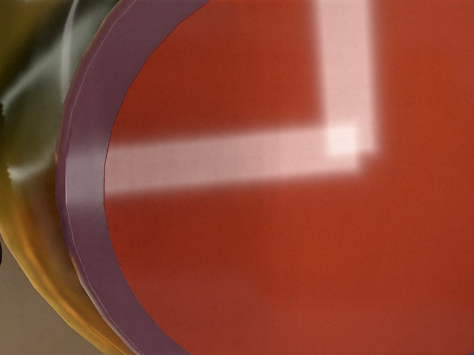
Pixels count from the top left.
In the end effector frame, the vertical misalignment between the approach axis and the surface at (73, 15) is 2.7 centimeters up.
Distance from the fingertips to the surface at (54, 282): 4.4 centimeters.
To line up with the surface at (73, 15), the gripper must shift left.
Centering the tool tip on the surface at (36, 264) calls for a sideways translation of 4.3 centimeters left.
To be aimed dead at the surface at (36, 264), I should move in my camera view down.
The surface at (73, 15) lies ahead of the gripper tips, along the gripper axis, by 0.8 centimeters.
